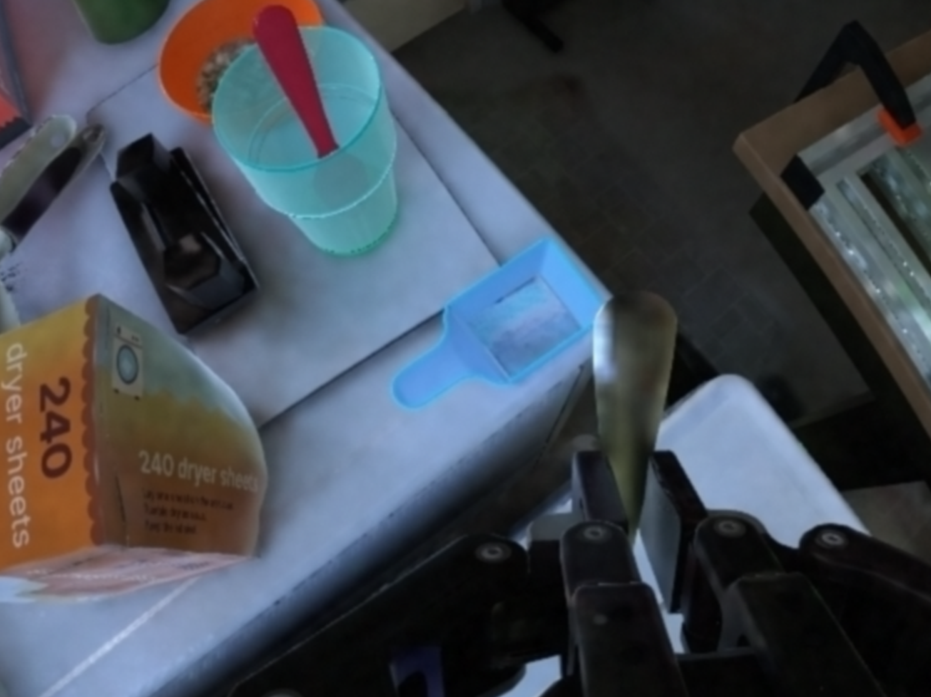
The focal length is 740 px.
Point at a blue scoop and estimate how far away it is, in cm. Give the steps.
Position in the image: (535, 328)
Opposite edges: (396, 400), (581, 277)
Apparent size = √((581 − 396)² + (400 − 277)²) = 222 px
Real size ≈ 12.8 cm
Distance = focal length × real size / apparent size = 740 × 12.8 / 222 = 42.7 cm
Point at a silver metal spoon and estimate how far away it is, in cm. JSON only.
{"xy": [642, 350], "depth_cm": 15.4}
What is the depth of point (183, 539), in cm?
32.3
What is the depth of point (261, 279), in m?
0.46
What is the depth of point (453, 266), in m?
0.46
